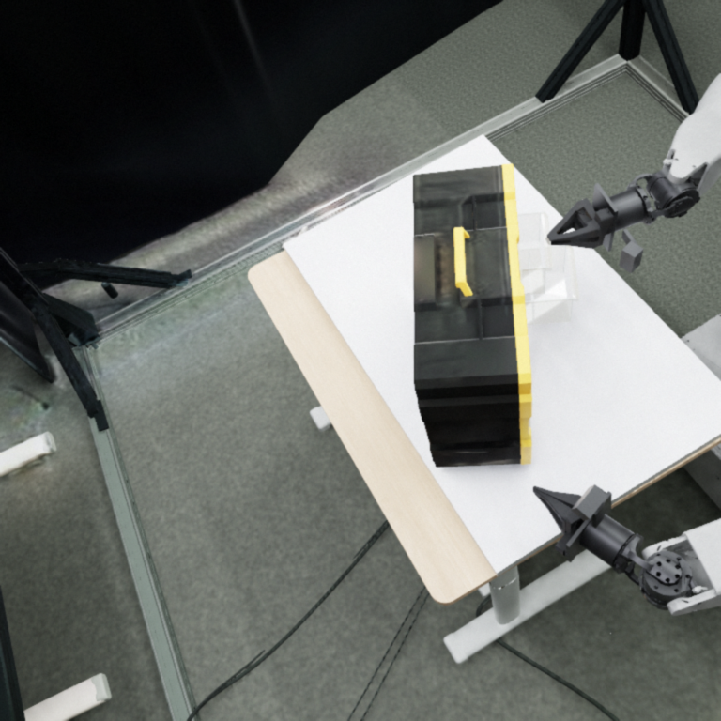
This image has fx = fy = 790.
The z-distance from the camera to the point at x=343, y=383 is 5 ft.
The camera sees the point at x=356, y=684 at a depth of 6 ft.
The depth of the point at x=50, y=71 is 7 ft.
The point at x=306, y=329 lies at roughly 5 ft from the camera.
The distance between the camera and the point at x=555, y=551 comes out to 6 ft.
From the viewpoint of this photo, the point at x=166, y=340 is 8 ft away.
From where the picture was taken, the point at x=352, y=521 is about 7 ft away.
